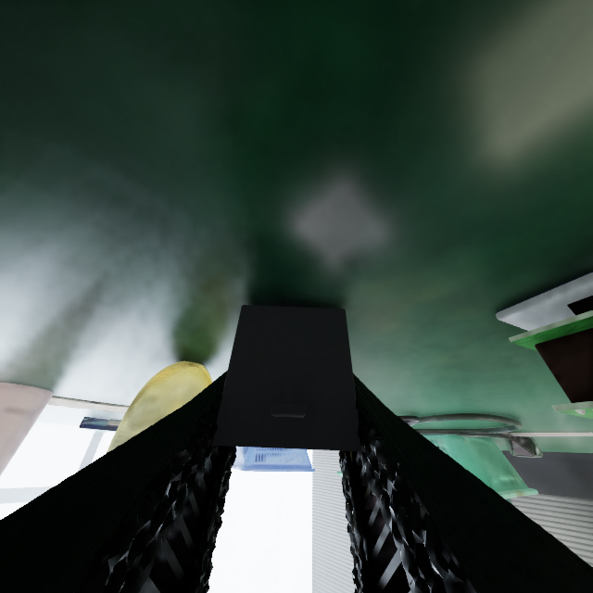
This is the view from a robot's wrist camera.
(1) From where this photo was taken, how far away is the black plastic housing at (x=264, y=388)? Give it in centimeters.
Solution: about 6.4 centimeters
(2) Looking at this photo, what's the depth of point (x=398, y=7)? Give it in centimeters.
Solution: about 2.7 centimeters
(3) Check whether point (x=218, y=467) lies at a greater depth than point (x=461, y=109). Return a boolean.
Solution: true
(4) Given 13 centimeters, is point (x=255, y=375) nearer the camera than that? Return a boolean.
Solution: true
